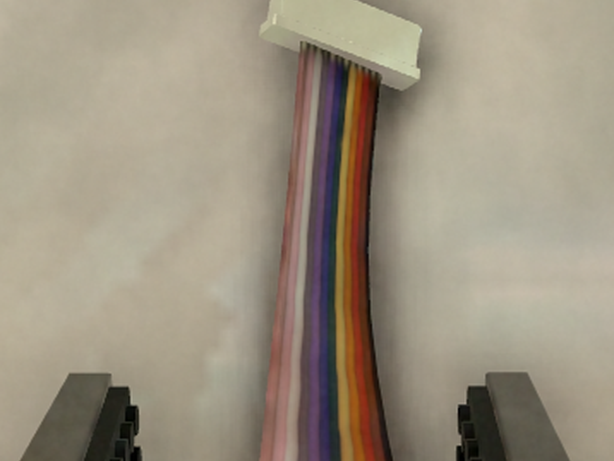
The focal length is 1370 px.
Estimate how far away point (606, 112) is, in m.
0.183
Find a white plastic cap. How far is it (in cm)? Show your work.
Position in the image: (373, 43)
Opposite edges: (269, 4), (416, 59)
Size in pixels = sqrt((416 - 269)^2 + (59 - 4)^2) = 157 px
Actual size: about 2.1 cm
Distance from the camera = focal length * actual size / size in pixels = 1370 * 2.1 / 157 = 18.3 cm
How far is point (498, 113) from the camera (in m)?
0.186
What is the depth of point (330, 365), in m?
0.173
